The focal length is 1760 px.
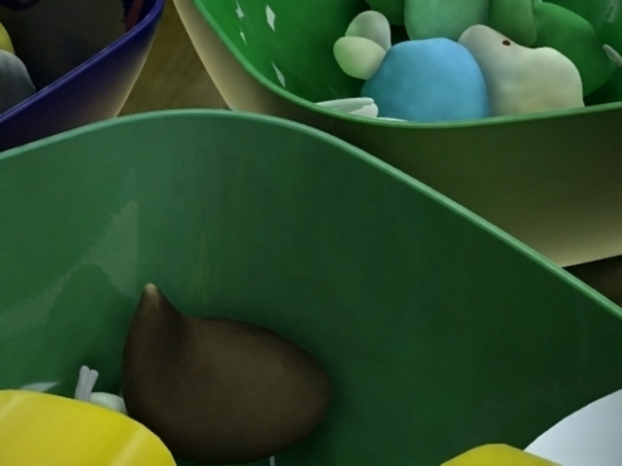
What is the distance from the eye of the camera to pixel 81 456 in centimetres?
12.8

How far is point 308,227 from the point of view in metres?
0.41

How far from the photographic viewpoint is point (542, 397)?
36.9 cm

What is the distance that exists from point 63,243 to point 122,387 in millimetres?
42

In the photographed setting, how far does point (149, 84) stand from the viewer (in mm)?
593

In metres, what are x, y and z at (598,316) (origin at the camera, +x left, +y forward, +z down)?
(-0.058, 0.356, 0.017)

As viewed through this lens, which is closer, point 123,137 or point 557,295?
point 557,295

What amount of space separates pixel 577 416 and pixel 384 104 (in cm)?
32.0

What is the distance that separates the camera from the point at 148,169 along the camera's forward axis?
0.41 meters

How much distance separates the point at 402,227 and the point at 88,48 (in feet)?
0.48

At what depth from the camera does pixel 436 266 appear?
38.8cm

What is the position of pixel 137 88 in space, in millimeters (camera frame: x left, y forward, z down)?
(58, 591, -48)

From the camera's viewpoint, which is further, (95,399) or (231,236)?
(231,236)

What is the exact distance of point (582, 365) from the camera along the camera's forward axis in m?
0.36

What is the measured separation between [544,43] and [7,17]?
16.5cm

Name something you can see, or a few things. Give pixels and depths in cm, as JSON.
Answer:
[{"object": "dark brown plush toy", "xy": [166, 375], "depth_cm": 38.5}]

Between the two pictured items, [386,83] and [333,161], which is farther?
[386,83]

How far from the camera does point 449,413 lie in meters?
0.39
